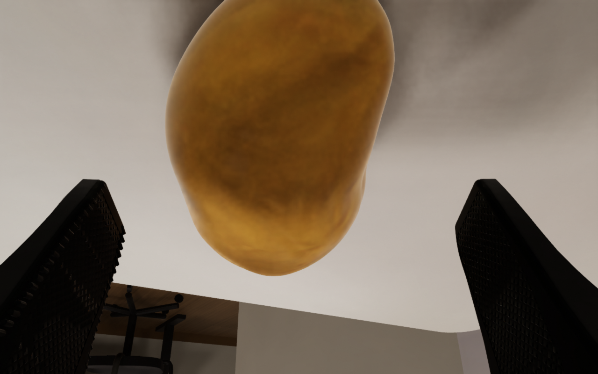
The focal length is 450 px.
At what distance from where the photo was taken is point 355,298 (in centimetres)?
38.9

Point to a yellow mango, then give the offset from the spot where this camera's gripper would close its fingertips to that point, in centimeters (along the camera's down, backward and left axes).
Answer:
[244,140], offset (-1.5, 3.7, 0.8)

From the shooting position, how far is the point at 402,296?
0.39 m

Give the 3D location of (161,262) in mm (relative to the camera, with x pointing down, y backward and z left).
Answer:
(52, -305, 94)

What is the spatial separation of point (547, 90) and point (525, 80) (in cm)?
1.1

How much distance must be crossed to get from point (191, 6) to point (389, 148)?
9.8cm

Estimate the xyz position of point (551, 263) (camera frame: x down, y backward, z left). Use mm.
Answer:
(16, -95, -54)

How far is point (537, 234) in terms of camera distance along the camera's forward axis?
0.336ft

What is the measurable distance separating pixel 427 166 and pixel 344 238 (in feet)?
0.29

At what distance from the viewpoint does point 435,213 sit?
0.24m

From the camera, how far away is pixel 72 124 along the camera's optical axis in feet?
0.56

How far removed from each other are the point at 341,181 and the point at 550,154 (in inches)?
4.99

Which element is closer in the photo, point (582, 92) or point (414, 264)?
point (582, 92)

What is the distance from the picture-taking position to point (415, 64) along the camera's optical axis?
143mm

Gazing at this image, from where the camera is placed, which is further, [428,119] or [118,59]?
[428,119]

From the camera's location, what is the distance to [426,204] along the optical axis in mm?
232

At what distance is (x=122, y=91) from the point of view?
0.504ft

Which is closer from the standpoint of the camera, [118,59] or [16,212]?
[118,59]
